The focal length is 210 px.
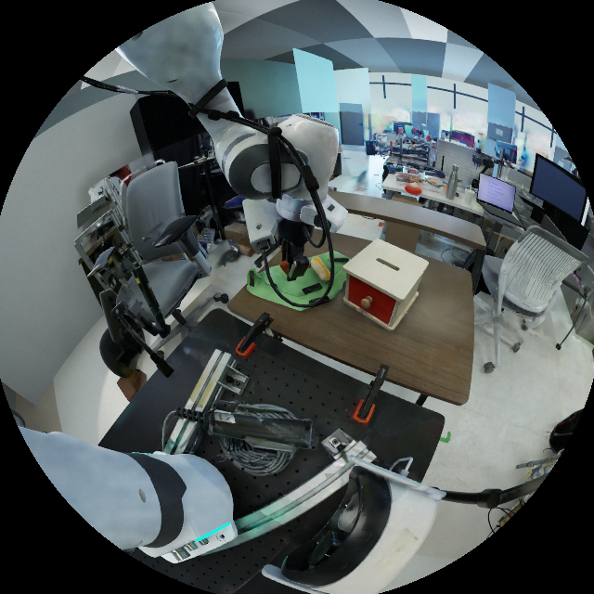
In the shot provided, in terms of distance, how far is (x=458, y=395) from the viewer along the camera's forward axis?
1.000 ft

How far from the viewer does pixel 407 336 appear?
42.1 centimetres

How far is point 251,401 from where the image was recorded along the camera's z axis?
1.155 feet

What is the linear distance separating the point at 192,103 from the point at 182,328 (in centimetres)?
129.1

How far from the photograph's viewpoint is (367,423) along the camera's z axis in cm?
30.0

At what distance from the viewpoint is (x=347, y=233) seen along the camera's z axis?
2.002 meters

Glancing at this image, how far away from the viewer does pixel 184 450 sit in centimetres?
25.5

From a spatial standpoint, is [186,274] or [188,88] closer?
[188,88]

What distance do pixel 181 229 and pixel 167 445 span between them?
2.548 feet

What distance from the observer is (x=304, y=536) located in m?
0.178

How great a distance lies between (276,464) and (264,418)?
8.2 cm

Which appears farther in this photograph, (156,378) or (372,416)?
(156,378)

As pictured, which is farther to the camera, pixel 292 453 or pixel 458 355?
pixel 458 355

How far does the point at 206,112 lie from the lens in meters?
0.204

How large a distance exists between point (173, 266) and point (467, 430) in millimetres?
1862

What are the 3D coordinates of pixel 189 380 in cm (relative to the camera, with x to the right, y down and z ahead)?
(-23.5, 18.4, 39.9)

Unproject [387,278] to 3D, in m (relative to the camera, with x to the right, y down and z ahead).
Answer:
(0.180, -0.036, 0.396)
